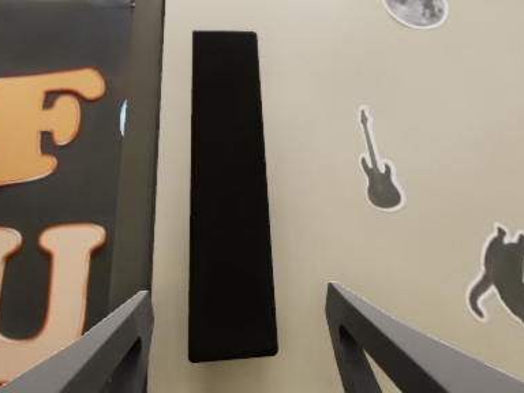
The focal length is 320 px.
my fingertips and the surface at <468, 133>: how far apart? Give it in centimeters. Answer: ~16.7 cm
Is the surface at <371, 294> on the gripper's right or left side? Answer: Right
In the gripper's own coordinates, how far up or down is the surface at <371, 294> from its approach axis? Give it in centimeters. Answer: Down 2.5 cm
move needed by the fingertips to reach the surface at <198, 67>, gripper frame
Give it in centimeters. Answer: Left 1.5 cm, up 7.4 cm and forward 6.5 cm
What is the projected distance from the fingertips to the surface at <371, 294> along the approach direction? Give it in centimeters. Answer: ~2.6 cm
